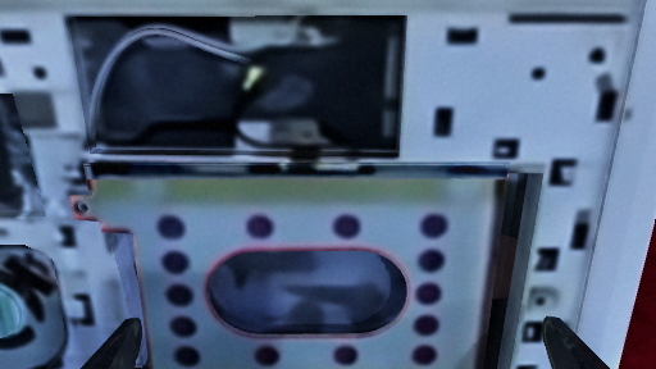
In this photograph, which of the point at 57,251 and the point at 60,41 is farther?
the point at 57,251

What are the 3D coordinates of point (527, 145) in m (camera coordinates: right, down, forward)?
(0.047, -0.009, 0.141)

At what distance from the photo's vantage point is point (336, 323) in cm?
17.3

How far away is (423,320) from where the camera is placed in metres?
0.16

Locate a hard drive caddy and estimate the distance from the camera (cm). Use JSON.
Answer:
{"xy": [450, 332], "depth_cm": 16.2}

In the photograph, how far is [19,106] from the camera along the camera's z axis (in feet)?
0.45

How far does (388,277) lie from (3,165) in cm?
10.3

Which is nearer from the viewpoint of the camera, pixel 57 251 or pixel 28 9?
pixel 28 9

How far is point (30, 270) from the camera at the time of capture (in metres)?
0.16

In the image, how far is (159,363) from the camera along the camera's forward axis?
165 millimetres

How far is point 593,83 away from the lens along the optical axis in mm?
135

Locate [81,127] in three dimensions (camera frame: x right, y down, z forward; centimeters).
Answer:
(-5.7, -1.3, 13.8)

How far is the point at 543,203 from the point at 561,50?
0.04 meters

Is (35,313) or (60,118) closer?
(60,118)

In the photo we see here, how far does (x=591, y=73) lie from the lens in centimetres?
13.4

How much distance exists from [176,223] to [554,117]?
0.309ft

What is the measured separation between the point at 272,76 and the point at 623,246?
9.7 centimetres

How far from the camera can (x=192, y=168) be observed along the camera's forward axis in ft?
0.47
